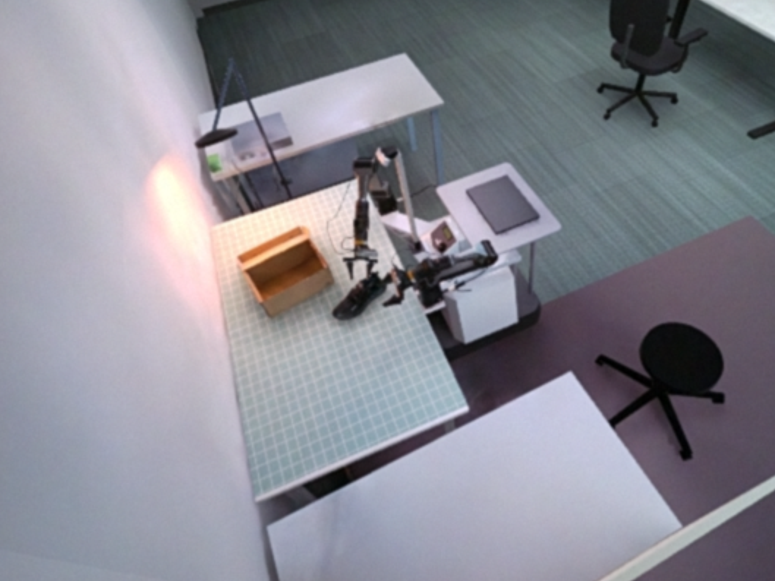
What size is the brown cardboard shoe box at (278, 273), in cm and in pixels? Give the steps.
Actual size ≈ 34.8 cm
Edges: (252, 288), (319, 251)
Apparent size = √((319 - 252)² + (288 - 251)²) = 77 px
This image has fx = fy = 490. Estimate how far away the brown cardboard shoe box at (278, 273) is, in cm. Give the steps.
Depth = focal length × actual size / apparent size = 490 × 34.8 / 77 = 221.5 cm
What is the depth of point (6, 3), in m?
1.267
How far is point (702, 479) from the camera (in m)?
2.309
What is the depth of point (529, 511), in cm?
160.3
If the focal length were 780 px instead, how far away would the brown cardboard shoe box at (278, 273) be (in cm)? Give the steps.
Depth = focal length × actual size / apparent size = 780 × 34.8 / 77 = 352.5 cm
